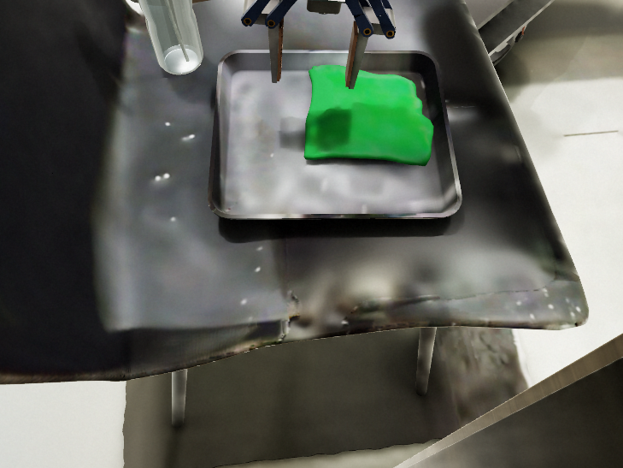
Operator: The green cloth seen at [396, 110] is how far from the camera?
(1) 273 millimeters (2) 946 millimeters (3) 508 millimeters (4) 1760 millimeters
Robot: 3
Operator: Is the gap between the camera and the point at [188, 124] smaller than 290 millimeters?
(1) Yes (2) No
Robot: 2
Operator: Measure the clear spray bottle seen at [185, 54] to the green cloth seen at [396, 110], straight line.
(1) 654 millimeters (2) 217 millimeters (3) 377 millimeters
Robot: 2
